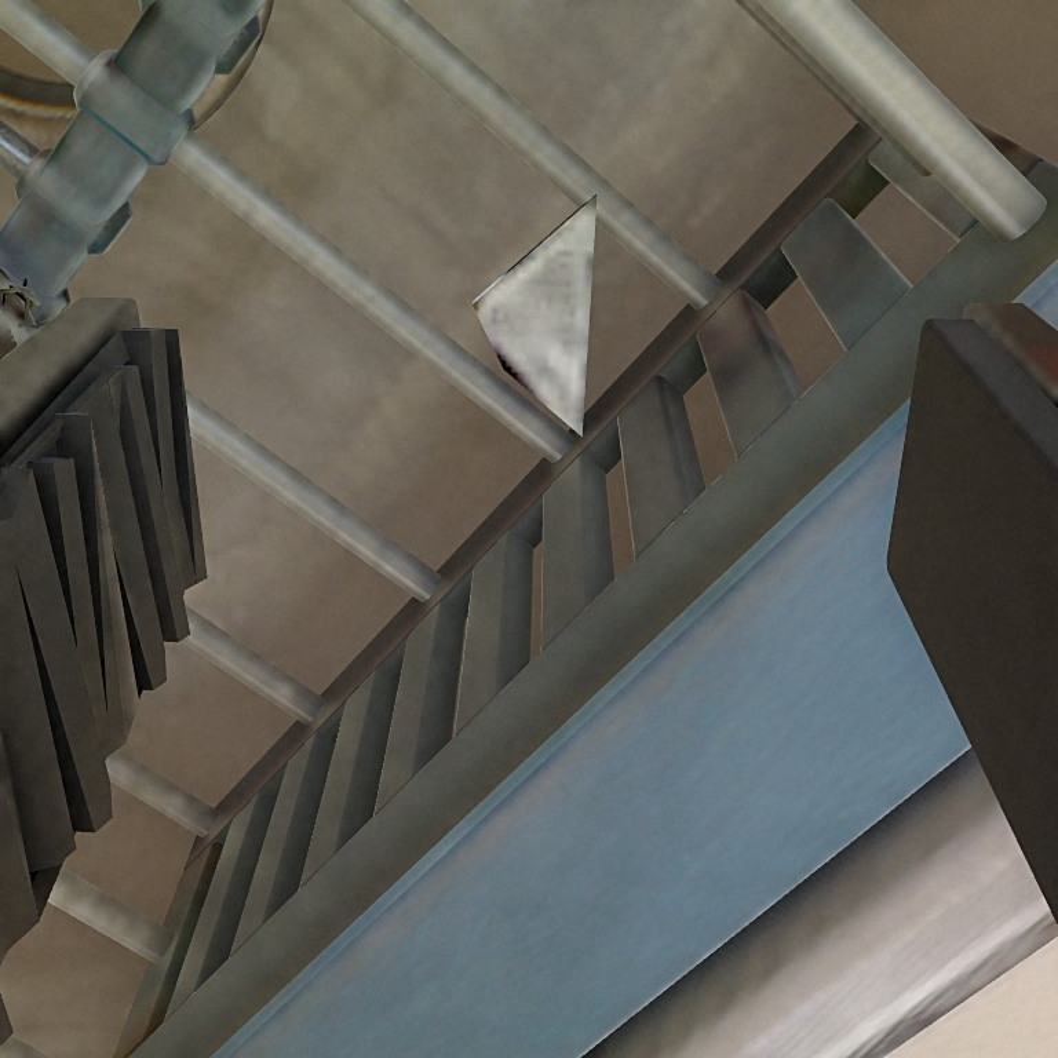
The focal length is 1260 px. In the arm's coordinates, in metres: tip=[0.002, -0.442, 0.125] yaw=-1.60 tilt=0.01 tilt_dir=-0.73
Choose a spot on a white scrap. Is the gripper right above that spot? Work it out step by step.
White scrap: at (554, 360)
Where the gripper would land: (545, 138)
Error right in the picture ≈ 0.001 m
Error up in the picture ≈ -0.035 m
Picture right, in the arm's axes = (cos(yaw), sin(yaw)) = (cos(-1.60), sin(-1.60)) = (-0.029, -1.000)
Picture up, in the arm's axes = (-sin(yaw), cos(yaw)) = (1.000, -0.029)
Move = error right × picture right + error up × picture up = 0.001 × (-0.029, -1.000) + (-0.035) × (1.000, -0.029) = (-0.035, 0.000) m
Goal = tip + move = (0.002, -0.442) + (-0.035, 0.000) = (-0.033, -0.442) m
Length of the move = √((-0.035)² + 0.000²) = 0.035 m
Lined up (within 0.02 m)? 0.035 ≥ 0.02, so no
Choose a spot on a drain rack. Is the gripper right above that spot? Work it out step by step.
Drain rack: at (535, 820)
Where the gripper would land: (545, 138)
Error right in the picture ≈ -0.001 m
Error up in the picture ≈ -0.063 m
Picture right, in the arm's axes = (cos(yaw), sin(yaw)) = (cos(-1.60), sin(-1.60)) = (-0.029, -1.000)
Picture up, in the arm's axes = (-sin(yaw), cos(yaw)) = (1.000, -0.029)
Move = error right × picture right + error up × picture up = -0.001 × (-0.029, -1.000) + (-0.063) × (1.000, -0.029) = (-0.063, 0.003) m
Goal = tip + move = (0.002, -0.442) + (-0.063, 0.003) = (-0.061, -0.439) m
Length of the move = √((-0.063)² + 0.003²) = 0.063 m
Lined up (within 0.02 m)? 0.063 ≥ 0.02, so no
